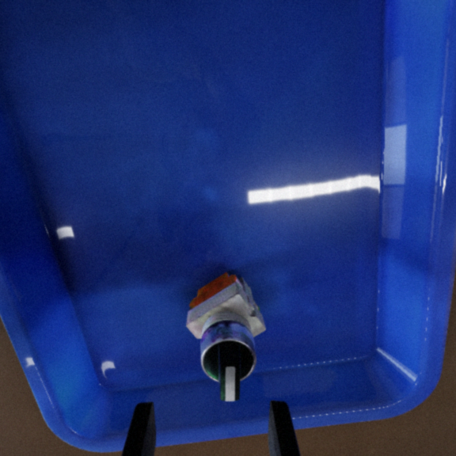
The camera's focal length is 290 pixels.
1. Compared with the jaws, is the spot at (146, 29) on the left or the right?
Left
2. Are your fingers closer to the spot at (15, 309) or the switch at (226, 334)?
The switch at (226, 334)
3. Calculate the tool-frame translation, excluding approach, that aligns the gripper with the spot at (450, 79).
Right by 11.1 cm, up by 13.0 cm
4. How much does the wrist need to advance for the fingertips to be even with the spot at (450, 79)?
6.2 cm
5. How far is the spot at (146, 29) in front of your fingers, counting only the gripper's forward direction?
8.9 cm
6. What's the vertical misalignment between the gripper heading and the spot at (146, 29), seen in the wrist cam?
Up by 15.9 cm
